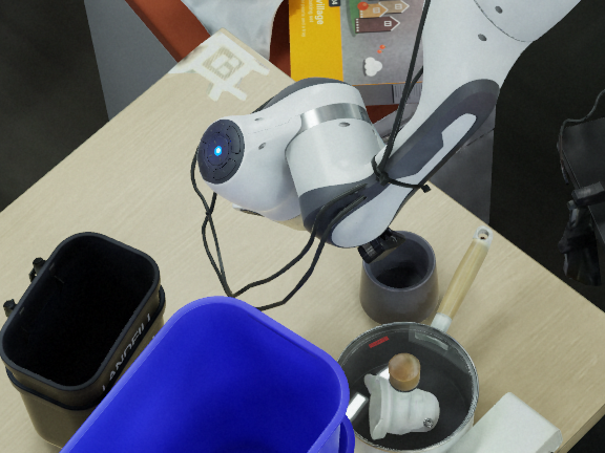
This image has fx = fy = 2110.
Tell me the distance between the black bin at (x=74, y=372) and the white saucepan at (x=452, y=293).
45 cm

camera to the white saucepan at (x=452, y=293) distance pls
247 cm

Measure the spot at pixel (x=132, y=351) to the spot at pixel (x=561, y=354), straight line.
52 cm

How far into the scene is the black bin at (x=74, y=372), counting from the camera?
247 cm

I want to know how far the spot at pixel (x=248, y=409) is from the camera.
224 cm

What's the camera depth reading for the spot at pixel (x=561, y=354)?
251 cm

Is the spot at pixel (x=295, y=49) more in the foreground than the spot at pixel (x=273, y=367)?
No

